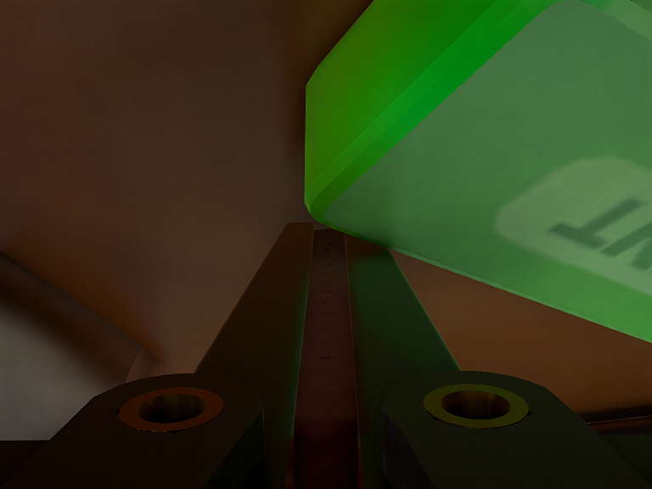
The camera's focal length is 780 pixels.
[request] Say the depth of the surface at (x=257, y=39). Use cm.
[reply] roughly 10.2 centimeters
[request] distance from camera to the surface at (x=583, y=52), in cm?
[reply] roughly 7.3 centimeters
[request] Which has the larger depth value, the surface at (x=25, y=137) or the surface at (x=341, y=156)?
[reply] the surface at (x=25, y=137)
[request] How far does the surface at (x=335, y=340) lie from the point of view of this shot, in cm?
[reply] roughly 7.3 centimeters
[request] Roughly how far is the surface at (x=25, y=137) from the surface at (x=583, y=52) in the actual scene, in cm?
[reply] roughly 8.3 centimeters
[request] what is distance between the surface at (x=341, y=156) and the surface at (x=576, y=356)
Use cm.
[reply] roughly 12.0 centimeters
